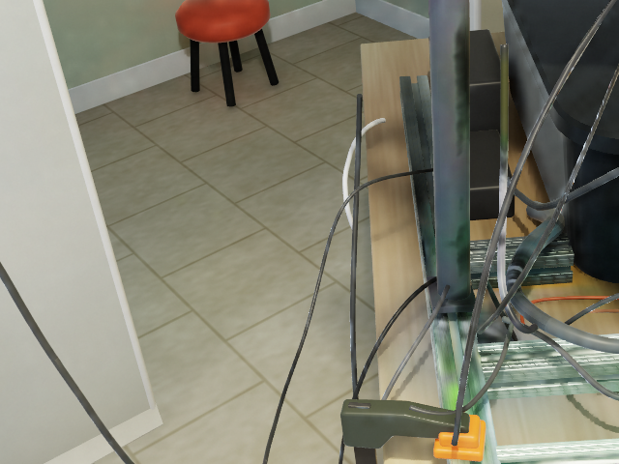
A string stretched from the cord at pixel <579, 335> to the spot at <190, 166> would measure 2.04 m.
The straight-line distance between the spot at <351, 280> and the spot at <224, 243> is 1.32 m.
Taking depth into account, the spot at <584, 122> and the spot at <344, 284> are 1.35 m apart.
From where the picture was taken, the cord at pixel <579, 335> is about 0.74 m away.
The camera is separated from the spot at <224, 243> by 2.34 m.
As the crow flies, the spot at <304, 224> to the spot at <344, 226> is 0.11 m.
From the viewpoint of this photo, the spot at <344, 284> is 2.15 m away.
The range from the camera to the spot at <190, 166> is 2.68 m.
